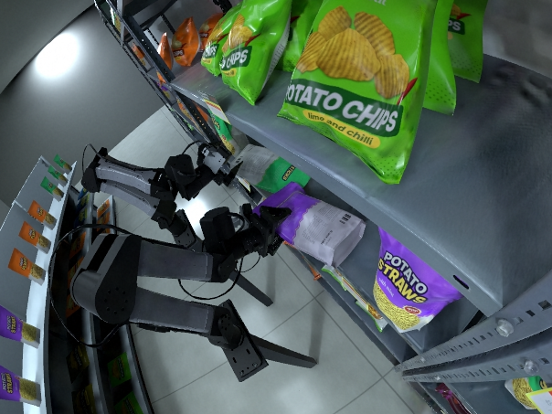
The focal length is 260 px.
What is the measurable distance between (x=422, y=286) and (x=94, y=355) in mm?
1721

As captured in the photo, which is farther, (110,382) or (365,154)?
(110,382)

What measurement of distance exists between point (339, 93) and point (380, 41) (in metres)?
0.071

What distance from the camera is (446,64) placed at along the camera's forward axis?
0.224 m

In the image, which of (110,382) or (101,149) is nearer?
(101,149)

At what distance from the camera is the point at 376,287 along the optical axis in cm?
43.4

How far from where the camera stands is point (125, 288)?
281mm

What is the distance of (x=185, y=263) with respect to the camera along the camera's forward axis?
0.414m

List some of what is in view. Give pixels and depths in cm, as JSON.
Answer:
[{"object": "lime chip bags", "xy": [260, 12], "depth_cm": 34.3}, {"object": "purple packet", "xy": [342, 232], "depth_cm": 55.2}]

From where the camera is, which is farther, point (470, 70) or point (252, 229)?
point (252, 229)

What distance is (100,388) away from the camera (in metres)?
0.952

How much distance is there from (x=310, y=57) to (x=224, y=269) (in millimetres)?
402

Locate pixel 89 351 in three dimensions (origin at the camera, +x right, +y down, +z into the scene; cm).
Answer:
(-113.8, 93.0, 113.0)

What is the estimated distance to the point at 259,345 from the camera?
629 mm

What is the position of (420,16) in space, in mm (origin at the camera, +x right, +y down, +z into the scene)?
(128, -157, 152)

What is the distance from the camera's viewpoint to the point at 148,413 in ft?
3.659

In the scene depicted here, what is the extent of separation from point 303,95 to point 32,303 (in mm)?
1969

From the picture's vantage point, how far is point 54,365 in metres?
0.991
